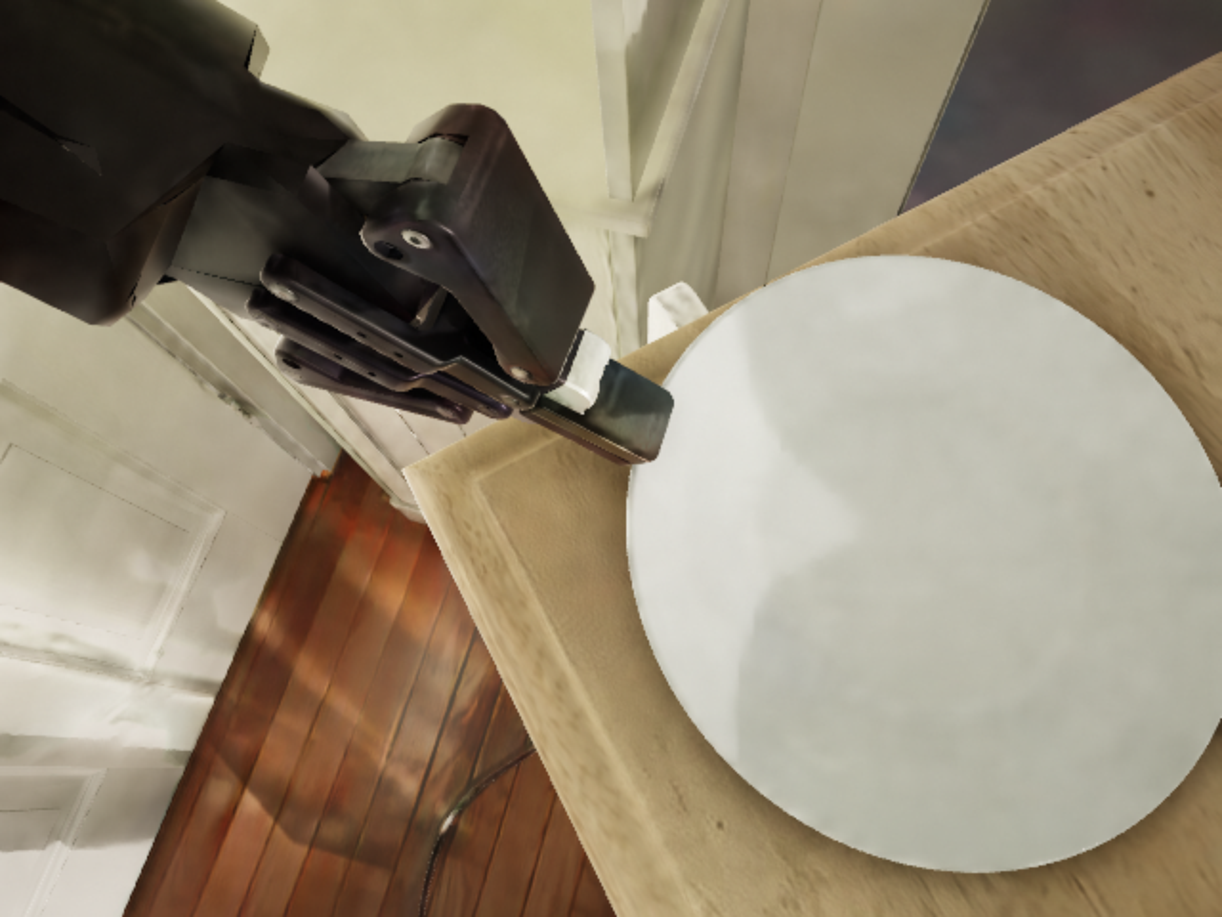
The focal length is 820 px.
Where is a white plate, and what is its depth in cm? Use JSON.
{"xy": [1035, 614], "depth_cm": 23.6}
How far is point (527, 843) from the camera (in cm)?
105.4
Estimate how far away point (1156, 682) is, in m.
0.224
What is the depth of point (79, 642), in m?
0.872
